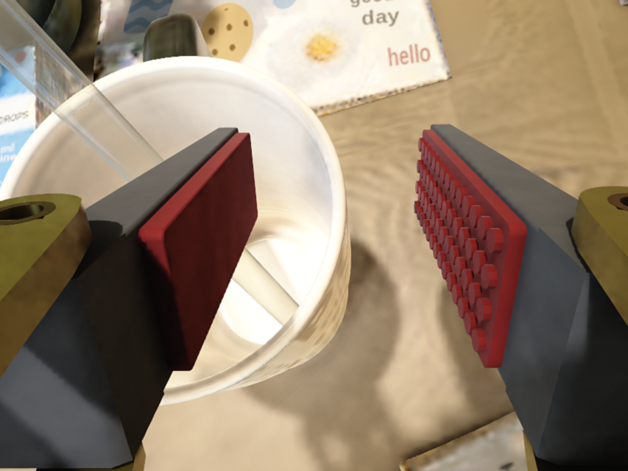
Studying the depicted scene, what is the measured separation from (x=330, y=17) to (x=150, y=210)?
0.261 meters

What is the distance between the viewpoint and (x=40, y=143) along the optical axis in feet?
0.390

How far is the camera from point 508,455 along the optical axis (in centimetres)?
19.0

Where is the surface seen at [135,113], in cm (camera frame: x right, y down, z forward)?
(-5.4, -3.7, 13.4)

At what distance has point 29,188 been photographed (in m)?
0.120

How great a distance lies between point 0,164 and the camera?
224mm

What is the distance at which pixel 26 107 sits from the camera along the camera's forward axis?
0.763 ft

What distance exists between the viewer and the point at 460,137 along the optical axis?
86mm

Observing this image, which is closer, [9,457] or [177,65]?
[9,457]

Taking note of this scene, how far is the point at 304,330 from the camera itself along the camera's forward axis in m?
0.102

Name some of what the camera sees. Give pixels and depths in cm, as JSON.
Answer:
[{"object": "clear straw", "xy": [1, 22], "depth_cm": 9.5}]

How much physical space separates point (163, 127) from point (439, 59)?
18.4 centimetres

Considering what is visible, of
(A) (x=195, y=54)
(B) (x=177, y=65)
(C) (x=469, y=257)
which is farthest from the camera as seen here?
(A) (x=195, y=54)

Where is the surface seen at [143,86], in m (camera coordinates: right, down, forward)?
(-0.049, -0.043, 0.126)

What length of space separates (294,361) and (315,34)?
0.715 ft

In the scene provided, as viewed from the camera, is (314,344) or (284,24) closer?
(314,344)

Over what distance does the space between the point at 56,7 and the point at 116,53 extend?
40 millimetres

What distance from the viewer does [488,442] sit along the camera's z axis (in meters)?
0.194
